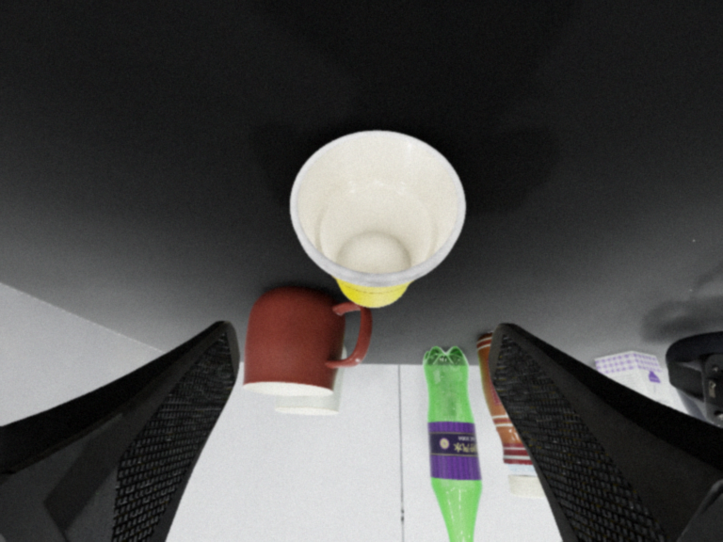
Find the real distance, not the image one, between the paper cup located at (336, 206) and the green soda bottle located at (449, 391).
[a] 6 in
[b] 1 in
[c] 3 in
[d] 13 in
[d] 13 in
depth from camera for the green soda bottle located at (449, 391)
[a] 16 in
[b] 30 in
[a] 16 in
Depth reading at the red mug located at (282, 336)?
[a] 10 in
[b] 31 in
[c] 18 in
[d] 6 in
[a] 10 in
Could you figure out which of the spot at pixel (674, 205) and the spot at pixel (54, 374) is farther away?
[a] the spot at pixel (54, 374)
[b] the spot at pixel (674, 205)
[a] the spot at pixel (54, 374)
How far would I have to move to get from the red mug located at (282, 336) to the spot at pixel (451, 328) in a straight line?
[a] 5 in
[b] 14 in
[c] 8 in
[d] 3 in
[c] 8 in
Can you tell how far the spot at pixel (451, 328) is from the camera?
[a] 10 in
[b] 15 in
[b] 15 in
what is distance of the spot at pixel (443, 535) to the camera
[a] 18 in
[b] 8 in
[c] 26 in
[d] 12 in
[a] 18 in
